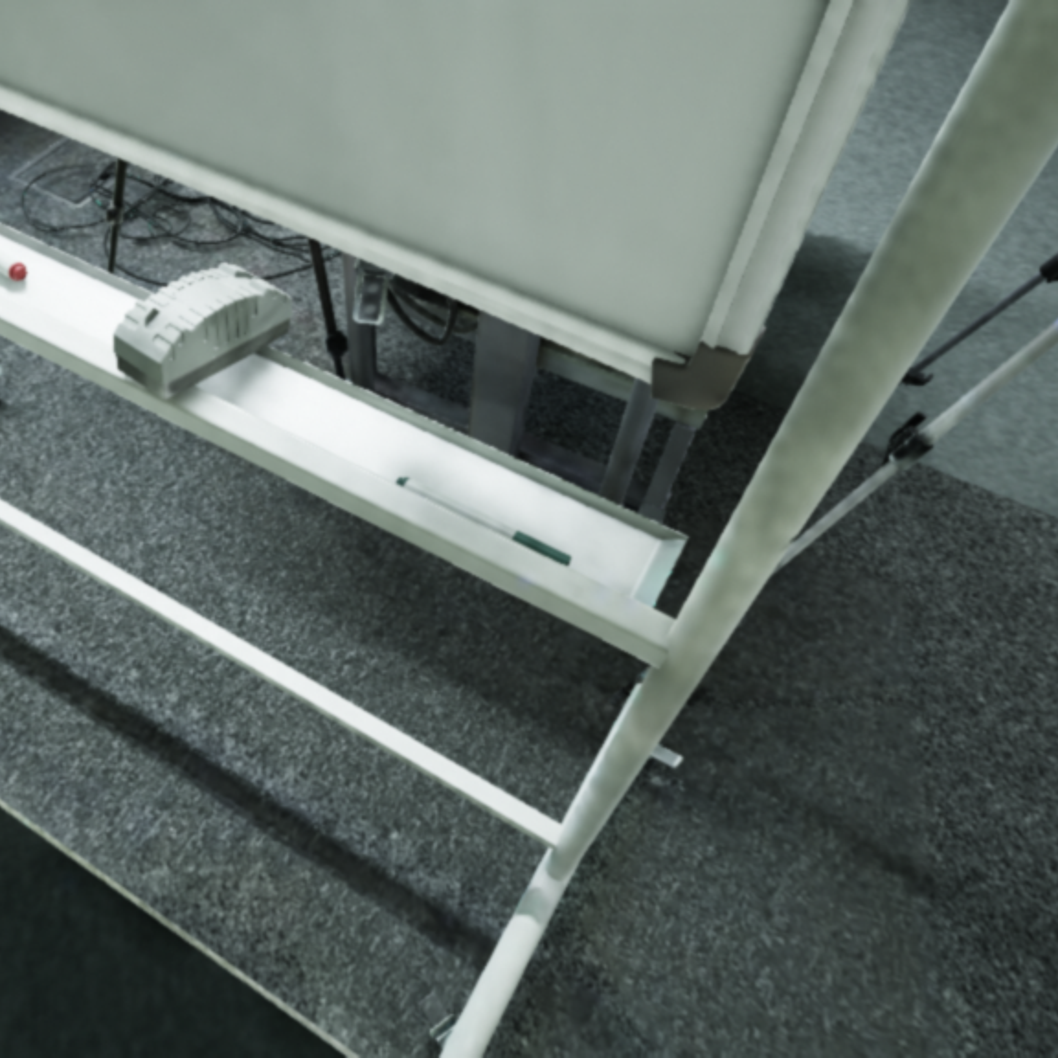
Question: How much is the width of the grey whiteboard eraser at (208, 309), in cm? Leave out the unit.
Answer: 7.4

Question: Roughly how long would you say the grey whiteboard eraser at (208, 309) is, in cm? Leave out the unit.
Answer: 13.4

